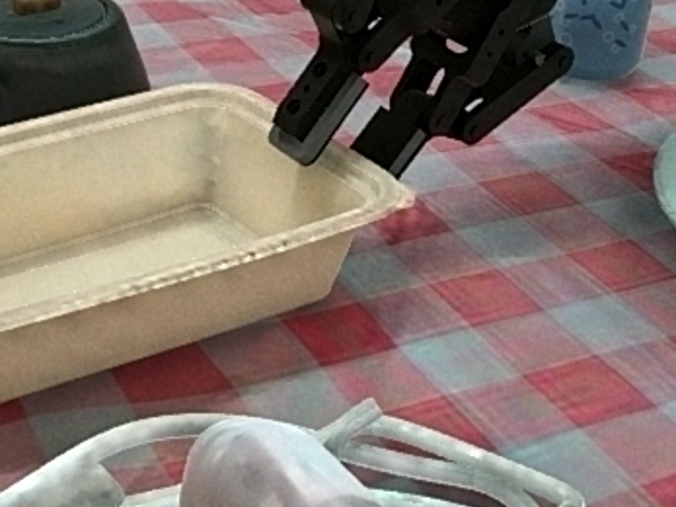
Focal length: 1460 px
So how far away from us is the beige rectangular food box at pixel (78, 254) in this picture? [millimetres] The beige rectangular food box at pixel (78, 254) lies at roughly 541 mm from the camera.
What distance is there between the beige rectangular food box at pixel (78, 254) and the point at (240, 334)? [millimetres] The point at (240, 334) lies at a distance from the beige rectangular food box at pixel (78, 254) of about 76 mm.
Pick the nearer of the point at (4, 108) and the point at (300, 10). Of the point at (300, 10) and the point at (4, 108), the one nearer the lens is the point at (4, 108).
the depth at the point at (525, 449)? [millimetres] In this image, the depth of the point at (525, 449) is roughly 462 mm.
